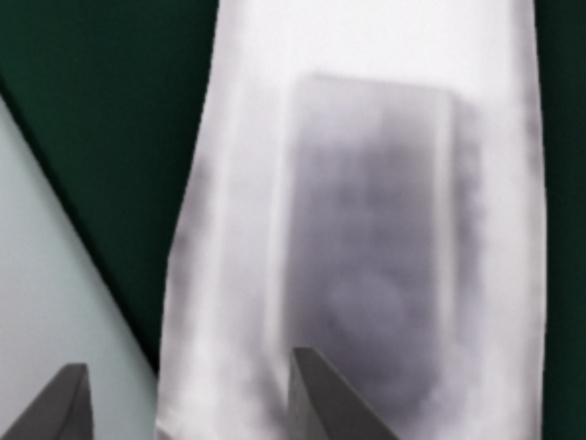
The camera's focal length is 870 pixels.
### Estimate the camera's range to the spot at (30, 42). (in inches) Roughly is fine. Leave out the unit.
8

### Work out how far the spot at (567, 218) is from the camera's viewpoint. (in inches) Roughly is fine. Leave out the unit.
8

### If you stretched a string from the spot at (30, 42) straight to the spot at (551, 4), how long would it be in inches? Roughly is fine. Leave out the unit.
5

